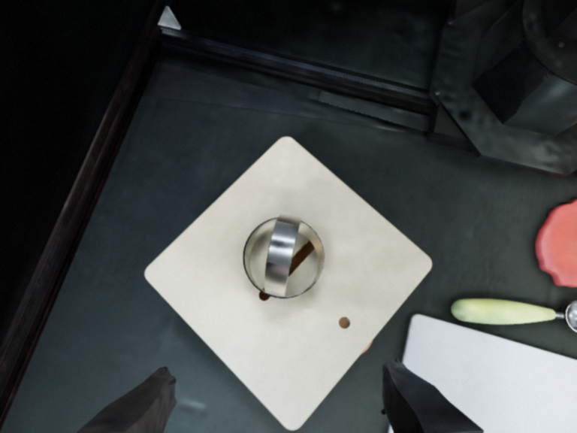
Cam view up-or-down from the gripper axis for point x=65, y=63 = up
point x=47, y=373 distance from fingertips = 32.5 centimetres
the melon baller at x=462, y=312 forward distance from tips along the gripper's axis = 17.2 centimetres
claw tip to the steel biscuit cutter distance = 5.9 centimetres
